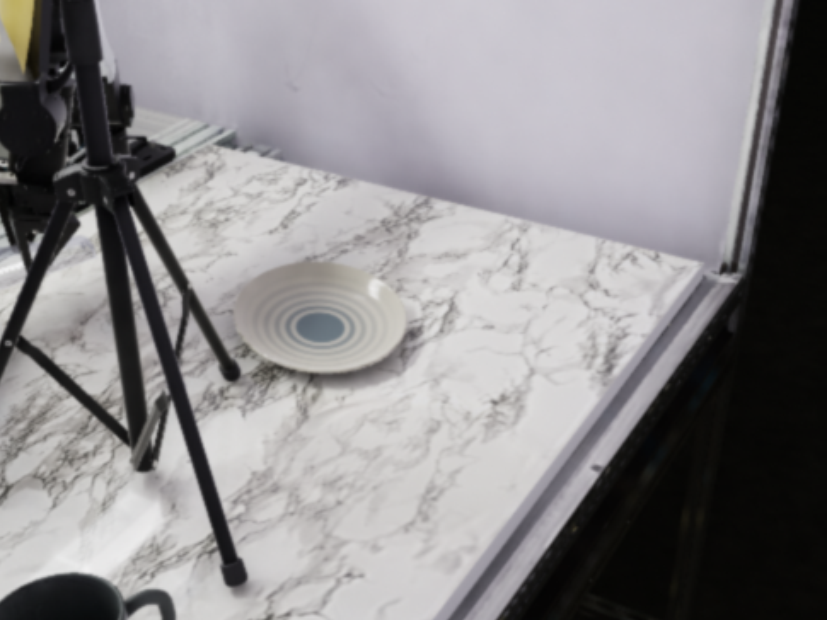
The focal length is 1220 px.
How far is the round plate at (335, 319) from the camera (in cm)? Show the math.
True size ~ 17.9 cm
Edges: (233, 317), (407, 317)
Size in the image = 407 - 233 = 174 px
Depth = focal length * true size / size in the image = 1220 * 17.9 / 174 = 125.5 cm
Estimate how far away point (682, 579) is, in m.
1.691
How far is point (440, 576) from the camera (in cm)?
96.1
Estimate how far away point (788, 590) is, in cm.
203.1
